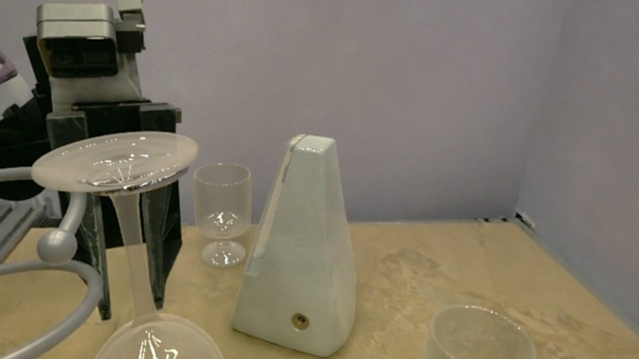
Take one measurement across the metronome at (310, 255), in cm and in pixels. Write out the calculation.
Physical size ≈ 18.6 cm
Edges: (284, 347), (338, 162)
Size in the image = √((338 - 284)² + (347 - 162)²) = 193 px
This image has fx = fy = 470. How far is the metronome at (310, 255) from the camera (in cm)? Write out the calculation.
Depth = focal length × physical size / size in the image = 470 × 18.6 / 193 = 45.3 cm
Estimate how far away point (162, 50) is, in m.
0.647
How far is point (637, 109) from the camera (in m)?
0.548
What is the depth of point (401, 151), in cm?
73.0
